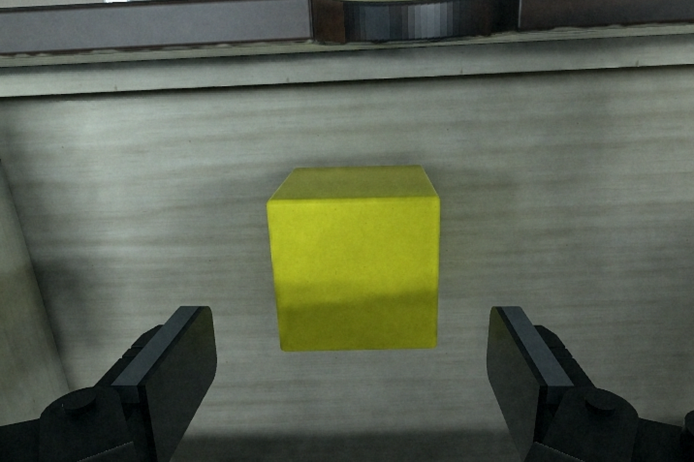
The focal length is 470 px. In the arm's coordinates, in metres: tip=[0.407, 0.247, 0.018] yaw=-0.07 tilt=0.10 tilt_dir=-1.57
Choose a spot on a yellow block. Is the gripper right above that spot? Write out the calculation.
Yellow block: pixel (329, 277)
Spot straight below the gripper: (353, 309)
Gap right in the image ≈ -0.007 m
Gap up in the image ≈ 0.011 m
Image right, in the arm's axes = (cos(yaw), sin(yaw)) = (cos(-0.07), sin(-0.07)) = (0.998, -0.070)
Image up, in the arm's axes = (-sin(yaw), cos(yaw)) = (0.070, 0.998)
Move = gap right × image right + gap up × image up = -0.007 × (0.998, -0.070) + 0.011 × (0.070, 0.998) = (-0.006, 0.011) m
New position = tip + move = (0.407, 0.247) + (-0.006, 0.011) = (0.401, 0.258) m
Distance to move = √((-0.006)² + 0.011²) = 0.013 m
Lined up (within 0.02 m)? 0.013 < 0.02, so yes
